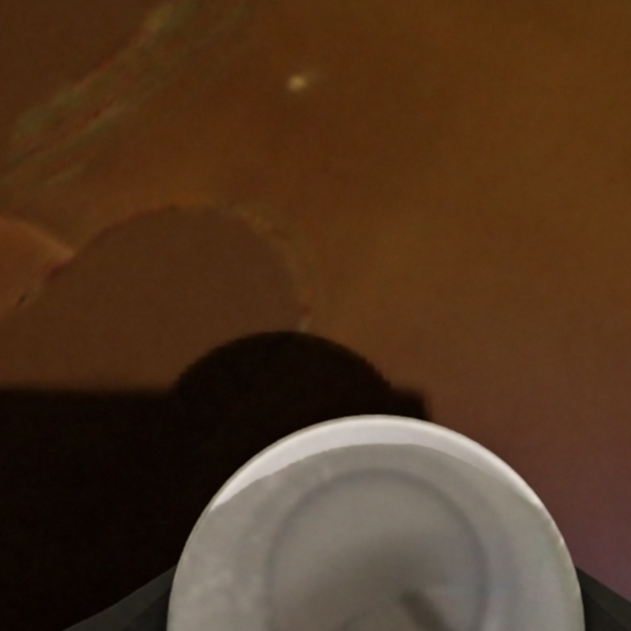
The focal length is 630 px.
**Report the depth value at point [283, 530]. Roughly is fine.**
The depth is 17cm.

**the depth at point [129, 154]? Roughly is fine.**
Approximately 22cm.

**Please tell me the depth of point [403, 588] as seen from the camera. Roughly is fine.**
Depth: 16cm.

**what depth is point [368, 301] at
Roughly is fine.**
Approximately 19cm.

